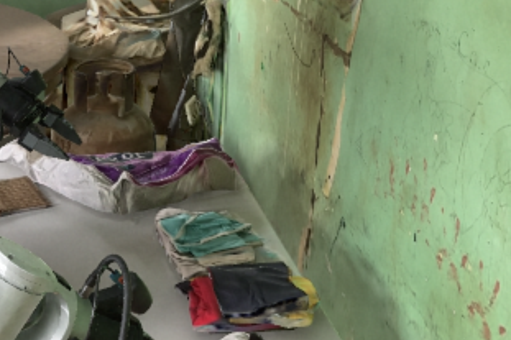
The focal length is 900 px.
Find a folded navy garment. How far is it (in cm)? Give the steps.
Pixel: (280, 294)
Endpoints: (215, 293), (297, 286)
Apparent size = √((297 - 215)² + (293 - 286)²) = 82 px
True size ≈ 13.9 cm
Distance from the camera = focal length · true size / apparent size = 900 · 13.9 / 82 = 152.6 cm
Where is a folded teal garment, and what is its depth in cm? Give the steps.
Pixel: (193, 238)
Endpoints: (166, 237), (252, 232)
Apparent size = √((252 - 166)² + (237 - 232)²) = 86 px
True size ≈ 16.6 cm
Distance from the camera = focal length · true size / apparent size = 900 · 16.6 / 86 = 173.7 cm
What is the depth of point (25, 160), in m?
1.94
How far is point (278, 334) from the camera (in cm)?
144.2
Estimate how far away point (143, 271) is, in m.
1.61
